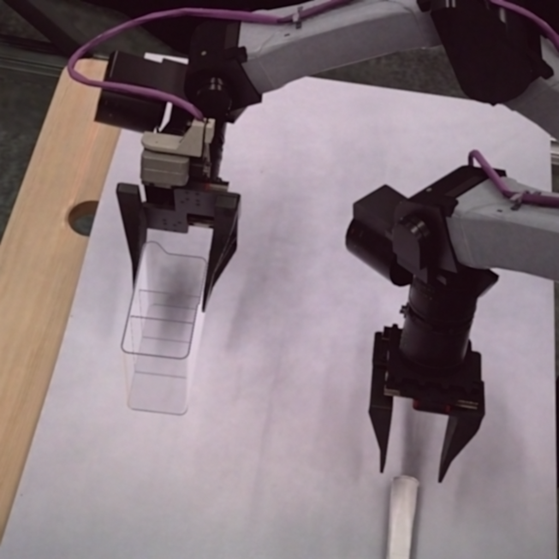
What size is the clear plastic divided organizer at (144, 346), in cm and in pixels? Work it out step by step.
Real span: about 15.3 cm
Edge pixels: (148, 412), (176, 253)
Span in the image = sqrt((176 - 148)^2 + (412 - 253)^2) = 161 px
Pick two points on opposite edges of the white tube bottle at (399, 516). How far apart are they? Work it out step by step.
Real span: about 2.2 cm
Edge pixels: (389, 516), (413, 518)
Span in the image = sqrt((413 - 389)^2 + (518 - 516)^2) = 24 px
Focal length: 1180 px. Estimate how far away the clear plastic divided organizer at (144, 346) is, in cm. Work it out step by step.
Depth = focal length * real span / span in the image = 1180 * 15.3 / 161 = 112.1 cm
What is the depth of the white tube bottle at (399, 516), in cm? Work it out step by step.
Depth = focal length * real span / span in the image = 1180 * 2.2 / 24 = 108.2 cm
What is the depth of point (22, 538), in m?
1.051
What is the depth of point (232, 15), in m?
1.077
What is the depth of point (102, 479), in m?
1.091
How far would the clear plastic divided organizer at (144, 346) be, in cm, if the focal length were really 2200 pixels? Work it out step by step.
Depth = focal length * real span / span in the image = 2200 * 15.3 / 161 = 209.1 cm
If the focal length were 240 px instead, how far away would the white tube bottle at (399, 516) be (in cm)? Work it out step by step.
Depth = focal length * real span / span in the image = 240 * 2.2 / 24 = 22.0 cm
